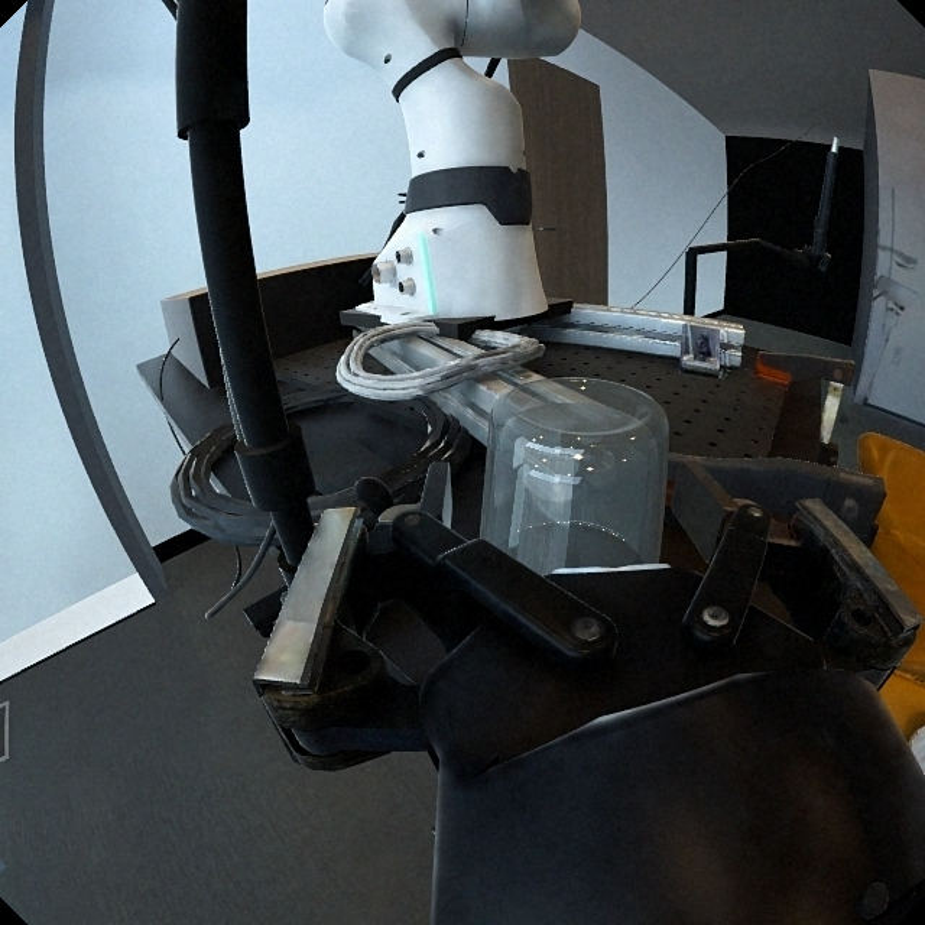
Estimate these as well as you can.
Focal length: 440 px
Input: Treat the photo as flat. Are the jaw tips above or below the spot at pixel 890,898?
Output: In the photo, the jaw tips are above the spot at pixel 890,898.
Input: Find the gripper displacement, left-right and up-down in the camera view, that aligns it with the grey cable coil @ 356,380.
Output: To center the grey cable coil @ 356,380 on the tool axis, the gripper moves 11.1 cm to the left and 0.7 cm up.
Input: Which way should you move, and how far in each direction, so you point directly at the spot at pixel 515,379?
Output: The sideways and vertical offset from the gripper's axis to the spot at pixel 515,379 is 1.2 cm to the left and 1.0 cm up.
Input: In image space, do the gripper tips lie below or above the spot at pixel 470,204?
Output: The gripper tips appear below the spot at pixel 470,204 in the shot.
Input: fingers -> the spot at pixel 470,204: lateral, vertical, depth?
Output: The arm brings its fingertips to the spot at pixel 470,204 by translating the gripper 4.1 cm to the left, 13.4 cm up and 23.6 cm forward.
